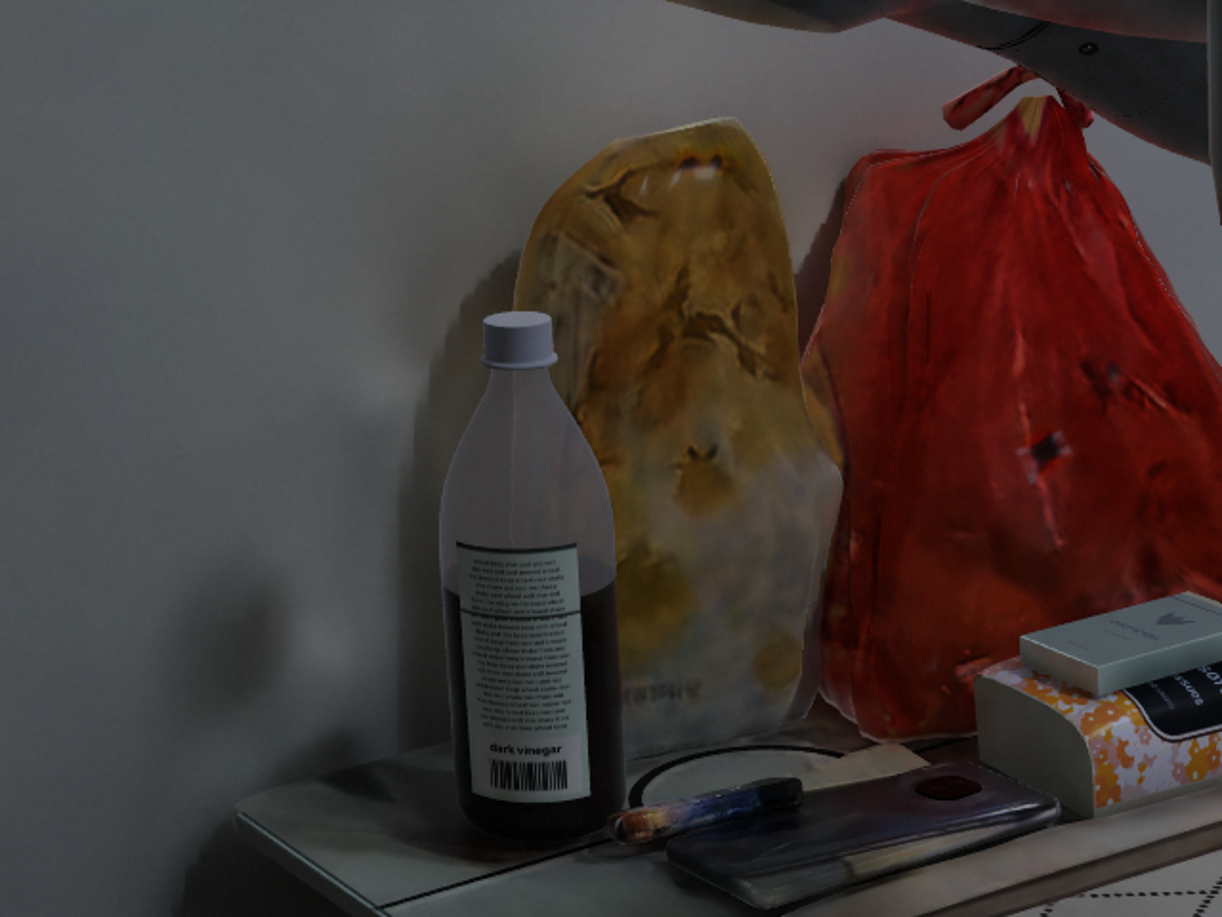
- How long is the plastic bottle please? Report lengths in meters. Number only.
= 0.23
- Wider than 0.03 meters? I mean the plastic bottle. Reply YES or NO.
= YES
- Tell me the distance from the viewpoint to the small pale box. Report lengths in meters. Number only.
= 1.30
